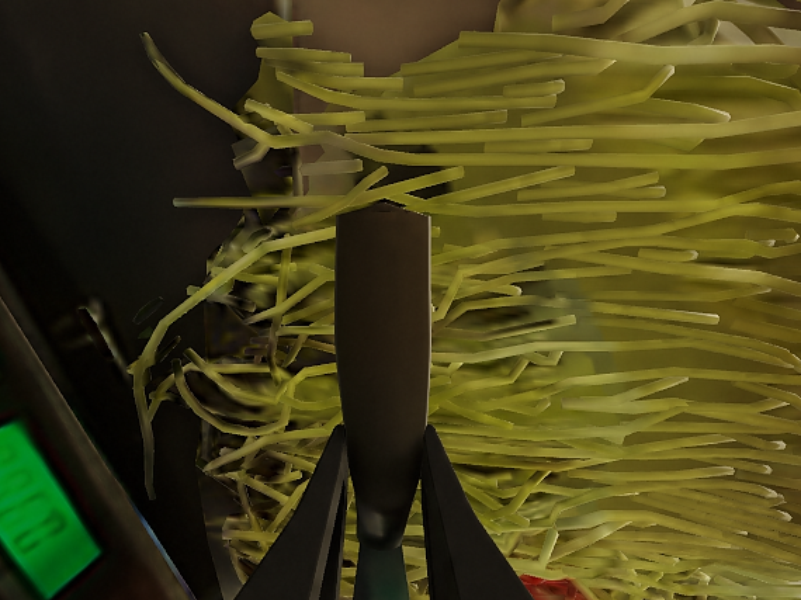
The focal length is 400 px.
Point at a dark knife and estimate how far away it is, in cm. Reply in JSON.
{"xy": [385, 461], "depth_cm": 10.9}
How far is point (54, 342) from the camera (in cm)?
16.1
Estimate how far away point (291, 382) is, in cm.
14.8
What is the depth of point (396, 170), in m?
0.132
